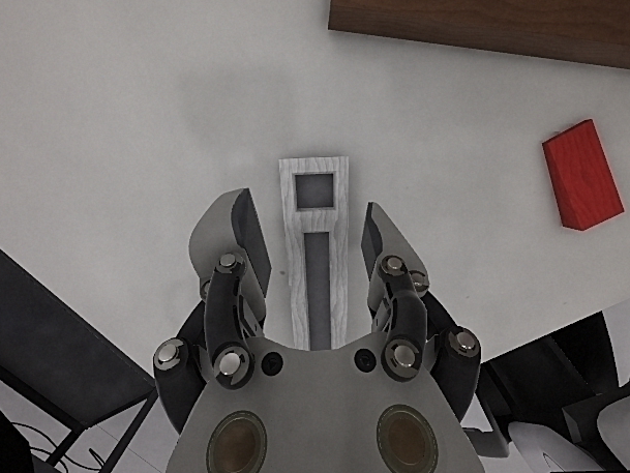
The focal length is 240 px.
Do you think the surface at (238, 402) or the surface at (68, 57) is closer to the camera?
surface at (238, 402)
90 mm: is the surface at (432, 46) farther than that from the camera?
Yes.
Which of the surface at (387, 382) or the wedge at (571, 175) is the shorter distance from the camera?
surface at (387, 382)
